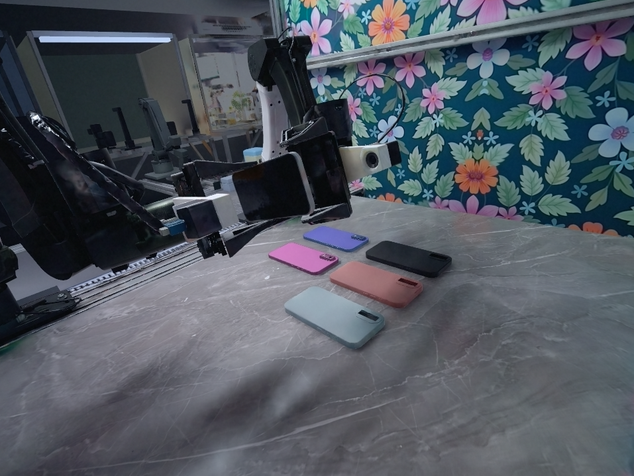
Q: Is the light blue phone case at [303, 306] at less than 30 cm from the camera? Reply YES or NO.
A: NO.
Q: How far away does point [609, 315] sit from the point where this was shot? Tell me briefly.
A: Approximately 44.5 cm.
Q: Distance from camera: which is greater, point [558, 231] or the pink phone case at [377, 285]? Tell me briefly.
A: The more distant is point [558, 231].
Q: What's the depth of the black phone case at [409, 258] in this frame? Tell me briefly.
A: It's about 62.0 cm away.
Q: Looking at this photo, what's the depth of point [285, 148]? Tell me briefly.
A: Estimated at 81.0 cm.
Q: From where this photo was taken, how far away is point [411, 181]? Tell me briefly.
A: Its depth is about 98.9 cm.
Q: Give me the range from the camera to point [488, 193]. Tell me briefly.
A: It's about 84.9 cm away.
